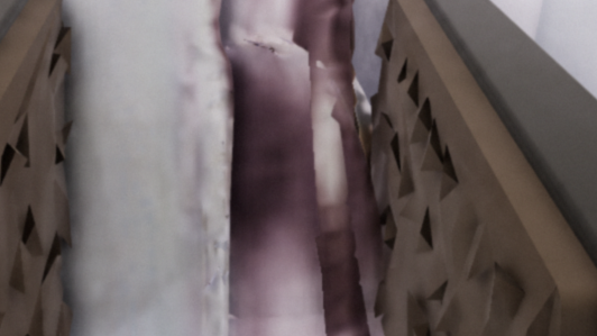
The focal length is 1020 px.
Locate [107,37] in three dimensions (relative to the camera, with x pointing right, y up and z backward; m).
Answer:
(-0.014, 0.010, -0.074)

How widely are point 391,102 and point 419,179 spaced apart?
0.012m

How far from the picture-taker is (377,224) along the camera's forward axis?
0.077 m

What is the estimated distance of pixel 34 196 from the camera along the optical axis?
62 mm

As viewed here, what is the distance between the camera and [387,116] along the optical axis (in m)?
0.077

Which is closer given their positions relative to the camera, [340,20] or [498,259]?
[498,259]

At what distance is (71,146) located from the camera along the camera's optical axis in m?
0.074

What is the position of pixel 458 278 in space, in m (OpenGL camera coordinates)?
(0.008, -0.006, -0.053)

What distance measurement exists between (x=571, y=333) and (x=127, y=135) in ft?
0.141

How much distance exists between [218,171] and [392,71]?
1.4cm

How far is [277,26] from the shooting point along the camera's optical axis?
76 mm

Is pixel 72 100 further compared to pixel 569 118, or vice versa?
pixel 72 100

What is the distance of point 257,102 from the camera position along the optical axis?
7.8 centimetres

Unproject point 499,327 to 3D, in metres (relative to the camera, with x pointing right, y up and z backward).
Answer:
(0.009, -0.007, -0.045)

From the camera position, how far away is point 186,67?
2.93 inches

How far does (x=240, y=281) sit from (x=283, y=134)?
0.038ft

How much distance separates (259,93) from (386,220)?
0.53 inches

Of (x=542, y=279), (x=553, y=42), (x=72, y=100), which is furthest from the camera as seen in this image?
(x=553, y=42)

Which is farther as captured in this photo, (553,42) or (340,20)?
(553,42)

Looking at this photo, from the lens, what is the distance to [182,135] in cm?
7.4

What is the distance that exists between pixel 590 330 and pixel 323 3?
0.139 feet

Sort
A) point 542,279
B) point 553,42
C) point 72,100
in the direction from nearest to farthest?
point 542,279
point 72,100
point 553,42

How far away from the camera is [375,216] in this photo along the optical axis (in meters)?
0.077
